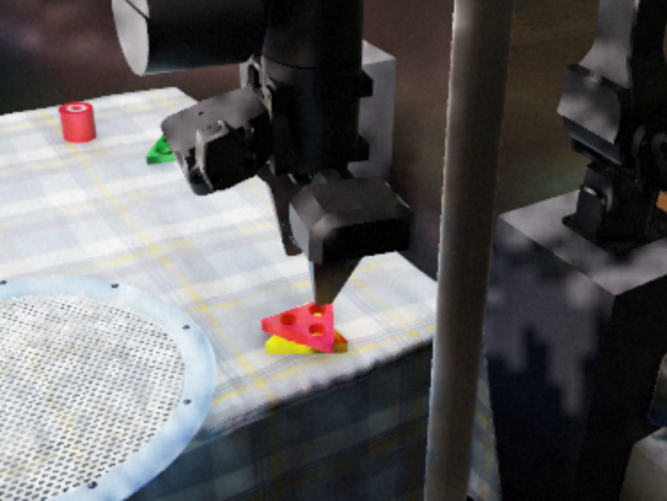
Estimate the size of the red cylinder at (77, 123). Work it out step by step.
Real size ≈ 3.9 cm
Edges: (74, 101), (80, 143)
Size in the image = sqrt((80 - 74)^2 + (143 - 101)^2) = 42 px
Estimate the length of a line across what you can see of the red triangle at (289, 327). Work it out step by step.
Real size ≈ 4.7 cm
Edges: (261, 327), (333, 327)
Size in the image = 333 - 261 = 72 px
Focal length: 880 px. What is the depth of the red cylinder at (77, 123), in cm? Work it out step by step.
Distance = focal length * real size / size in the image = 880 * 3.9 / 42 = 81.7 cm
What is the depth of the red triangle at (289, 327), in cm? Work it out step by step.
Distance = focal length * real size / size in the image = 880 * 4.7 / 72 = 57.4 cm
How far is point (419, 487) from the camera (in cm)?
67.0
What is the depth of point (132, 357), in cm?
54.5
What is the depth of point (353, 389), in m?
0.573
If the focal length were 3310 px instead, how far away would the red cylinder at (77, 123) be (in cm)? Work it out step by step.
Distance = focal length * real size / size in the image = 3310 * 3.9 / 42 = 307.4 cm
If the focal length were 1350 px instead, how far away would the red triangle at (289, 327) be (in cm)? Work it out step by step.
Distance = focal length * real size / size in the image = 1350 * 4.7 / 72 = 88.1 cm
